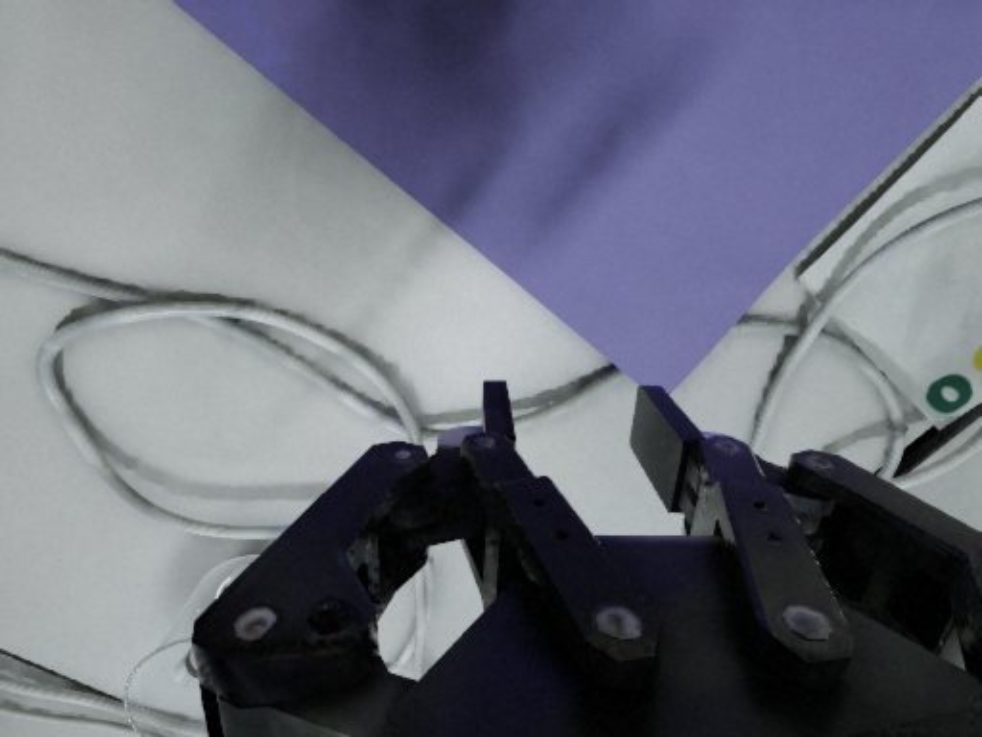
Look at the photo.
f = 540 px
Q1. Quick one: lateral offset from the jaws to the light grey cable at column 50, row 386? A rough figure will do. Tell me briefly.
A1. That's 10 inches to the left.

Q2. How far left/right must the TCP travel to sit in line with pixel column 83, row 108? A rough figure will do. Tell me briefly.
A2. Something like 8 inches to the left.

Q3. What is the separation between the fingertips and pixel column 447, row 73? A rough figure will do. Tell me briefly.
A3. About 7 inches straight-line.

Q4. How far would the fingers have to move in a straight line to touch pixel column 850, row 196? A rough figure will do. Tell me briefly.
A4. About 9 inches from pixel column 850, row 196.

